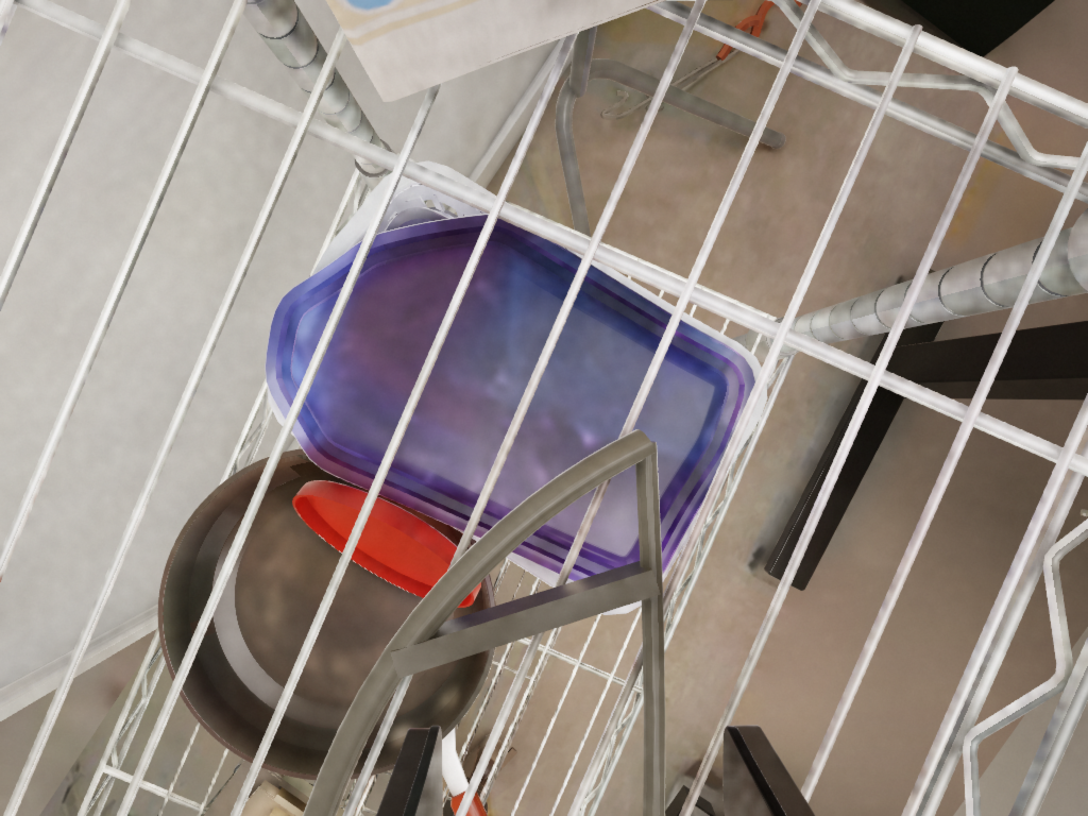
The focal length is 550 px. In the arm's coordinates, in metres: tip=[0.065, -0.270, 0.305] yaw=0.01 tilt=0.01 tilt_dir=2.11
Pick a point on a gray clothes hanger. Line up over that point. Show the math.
Gray clothes hanger: pixel (472, 632)
Going straight down, the gripper lands at: (561, 526)
Error right in the picture ≈ -0.028 m
Error up in the picture ≈ 0.019 m, ignoring height (the point only appears below the landing spot because of the viewpoint)
Picture right, in the arm's axes = (cos(yaw), sin(yaw)) = (cos(0.01), sin(0.01)) = (1.000, 0.010)
Picture up, in the arm's axes = (-sin(yaw), cos(yaw)) = (-0.010, 1.000)
Move = error right × picture right + error up × picture up = -0.028 × (1.000, 0.010) + 0.019 × (-0.010, 1.000) = (-0.028, 0.019) m
Target = tip + move = (0.065, -0.270) + (-0.028, 0.019) = (0.037, -0.251) m
Distance to move = √((-0.028)² + 0.019²) = 0.034 m
Lined up before moving (within 0.02 m)? 0.034 ≥ 0.02, so no
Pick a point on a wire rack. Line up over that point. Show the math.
Wire rack: pixel (974, 283)
Going straight down, the gripper lands at: (561, 526)
Error right in the picture ≈ 0.179 m
Error up in the picture ≈ 0.130 m
Picture right, in the arm's axes = (cos(yaw), sin(yaw)) = (cos(0.01), sin(0.01)) = (1.000, 0.010)
Picture up, in the arm's axes = (-sin(yaw), cos(yaw)) = (-0.010, 1.000)
Move = error right × picture right + error up × picture up = 0.179 × (1.000, 0.010) + 0.130 × (-0.010, 1.000) = (0.178, 0.132) m
Target = tip + move = (0.065, -0.270) + (0.178, 0.132) = (0.243, -0.138) m
Distance to move = √(0.178² + 0.132²) = 0.222 m
Lined up before moving (within 0.02 m)? 0.222 ≥ 0.02, so no
